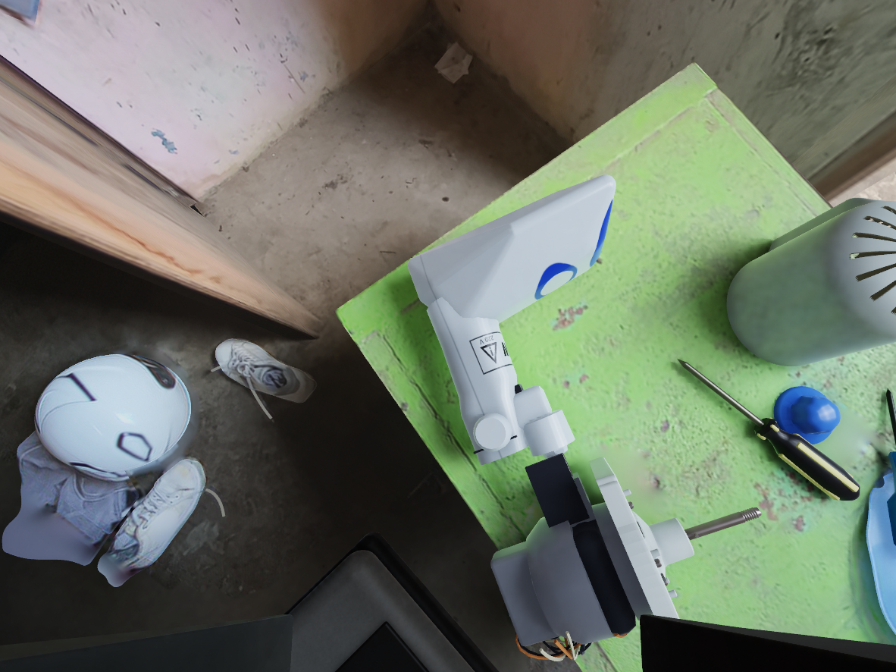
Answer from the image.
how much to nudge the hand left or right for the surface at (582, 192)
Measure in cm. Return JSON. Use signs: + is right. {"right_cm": 7.4}
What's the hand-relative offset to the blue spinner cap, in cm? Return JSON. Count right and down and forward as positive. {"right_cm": 29.9, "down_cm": -6.7, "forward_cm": 24.6}
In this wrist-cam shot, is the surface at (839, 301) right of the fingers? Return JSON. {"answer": true}
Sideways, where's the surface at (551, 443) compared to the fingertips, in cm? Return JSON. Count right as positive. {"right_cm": 5.7}
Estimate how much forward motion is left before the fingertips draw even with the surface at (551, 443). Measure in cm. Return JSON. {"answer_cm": 20.1}
